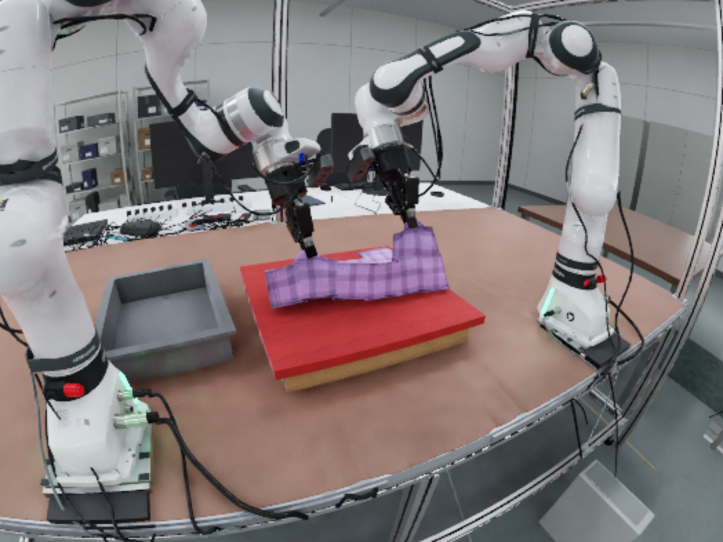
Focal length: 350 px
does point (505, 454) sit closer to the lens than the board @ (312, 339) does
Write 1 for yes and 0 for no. 0
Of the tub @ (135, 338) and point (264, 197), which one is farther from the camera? point (264, 197)
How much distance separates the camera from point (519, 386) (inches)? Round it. 24
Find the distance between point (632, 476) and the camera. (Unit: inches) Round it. 40
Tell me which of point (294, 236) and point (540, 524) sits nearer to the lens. point (294, 236)
